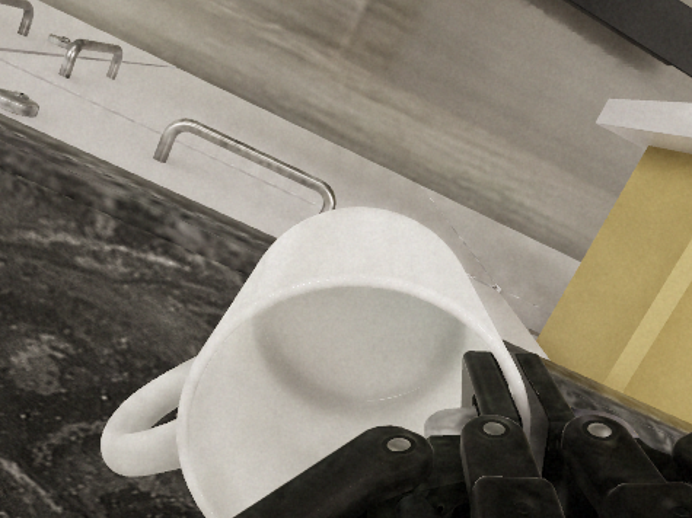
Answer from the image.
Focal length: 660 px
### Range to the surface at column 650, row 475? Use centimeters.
I'd estimate 10.8cm.

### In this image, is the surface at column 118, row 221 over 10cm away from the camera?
Yes

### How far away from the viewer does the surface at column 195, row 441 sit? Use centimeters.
Close to 15.3cm.

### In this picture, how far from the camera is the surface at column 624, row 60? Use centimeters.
Its depth is about 109.6cm.

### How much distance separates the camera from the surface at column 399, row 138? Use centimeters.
It's about 112.8cm away.

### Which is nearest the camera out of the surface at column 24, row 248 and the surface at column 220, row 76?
The surface at column 24, row 248 is closer.

